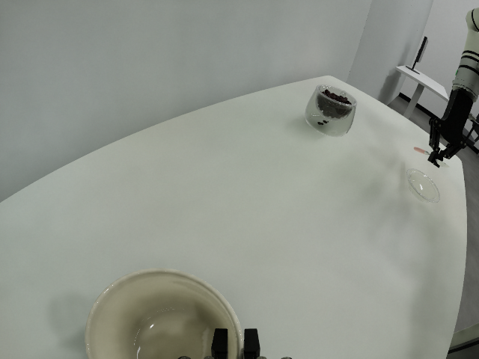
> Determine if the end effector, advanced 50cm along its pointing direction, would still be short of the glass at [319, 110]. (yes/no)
no
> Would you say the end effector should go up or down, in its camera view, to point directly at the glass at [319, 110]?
up
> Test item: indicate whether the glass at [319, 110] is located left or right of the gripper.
right
